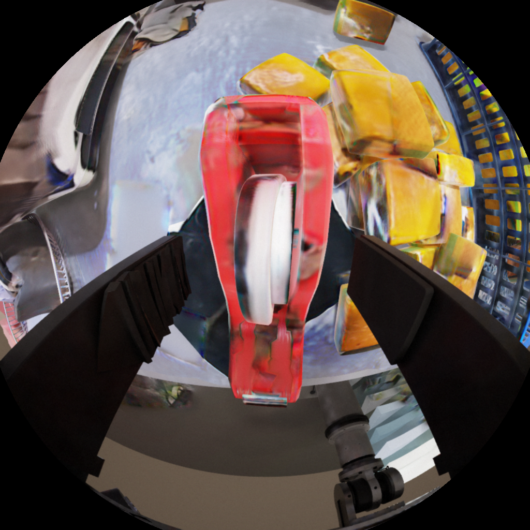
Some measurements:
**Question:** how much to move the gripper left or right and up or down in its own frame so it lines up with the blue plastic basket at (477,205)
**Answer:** Right 13.0 inches; up 2.1 inches.

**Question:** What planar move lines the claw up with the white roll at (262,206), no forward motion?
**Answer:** Left 0.1 inches; up 1.0 inches.

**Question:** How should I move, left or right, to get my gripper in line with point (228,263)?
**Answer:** Left.

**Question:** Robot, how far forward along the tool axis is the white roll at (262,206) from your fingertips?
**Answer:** Approx. 0.3 inches.

